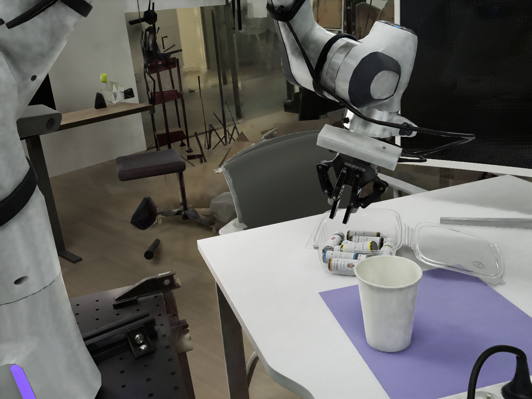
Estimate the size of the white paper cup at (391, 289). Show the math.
True span ≈ 12.8 cm
Edge pixels: (385, 255), (402, 349)
Apparent span = √((402 - 385)² + (349 - 255)²) = 96 px
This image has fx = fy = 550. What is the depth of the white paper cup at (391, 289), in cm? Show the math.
Depth = focal length · true span / apparent span = 550 · 12.8 / 96 = 73.3 cm
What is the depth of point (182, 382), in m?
0.654
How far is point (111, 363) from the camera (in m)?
0.705
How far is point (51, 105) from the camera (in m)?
1.595
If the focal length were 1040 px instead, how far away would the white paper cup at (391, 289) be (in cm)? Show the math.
Depth = focal length · true span / apparent span = 1040 · 12.8 / 96 = 138.7 cm
